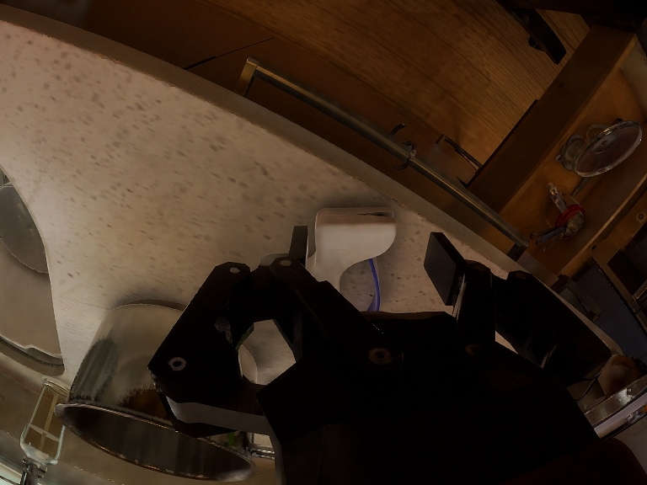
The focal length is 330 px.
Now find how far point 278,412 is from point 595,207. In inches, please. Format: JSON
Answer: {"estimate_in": 28.9}
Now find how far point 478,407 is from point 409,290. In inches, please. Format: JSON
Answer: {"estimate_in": 7.9}
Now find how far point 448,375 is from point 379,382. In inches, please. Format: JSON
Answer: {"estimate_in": 0.8}
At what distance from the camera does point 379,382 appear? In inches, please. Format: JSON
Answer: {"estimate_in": 2.8}
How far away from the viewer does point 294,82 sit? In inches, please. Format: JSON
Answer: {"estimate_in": 8.4}
